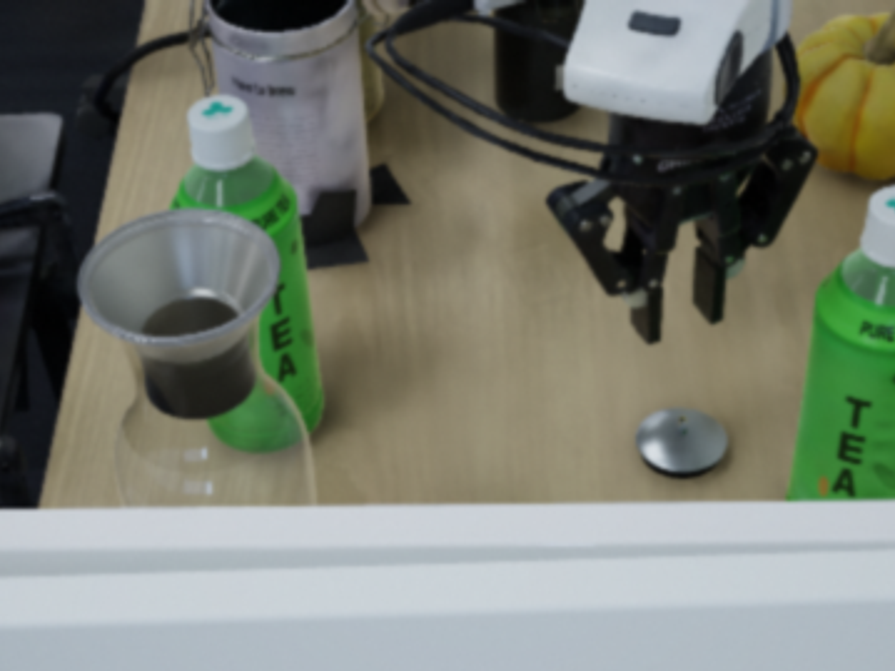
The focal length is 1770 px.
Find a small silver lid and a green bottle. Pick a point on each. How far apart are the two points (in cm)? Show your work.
Small silver lid: pixel (671, 450), depth ≈ 97.5 cm
Green bottle: pixel (866, 430), depth ≈ 85.9 cm
Gap in the image plane ≈ 8.1 cm
Depth gap = 97.5 - 85.9 = 11.6 cm
Straight-line distance = √(gap in the image plane² + depth gap²) = √(8.1² + 11.6²) = 14.1 cm
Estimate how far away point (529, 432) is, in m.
1.007
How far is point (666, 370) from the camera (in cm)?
103.9
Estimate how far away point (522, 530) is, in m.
0.369
